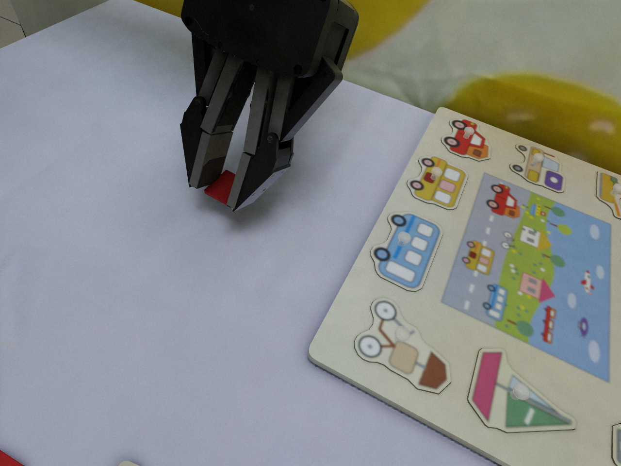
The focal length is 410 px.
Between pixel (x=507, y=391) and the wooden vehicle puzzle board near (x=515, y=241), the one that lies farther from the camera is the wooden vehicle puzzle board near (x=515, y=241).
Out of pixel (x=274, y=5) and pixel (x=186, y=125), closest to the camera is pixel (x=274, y=5).
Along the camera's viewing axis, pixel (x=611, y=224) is 13 inches out.
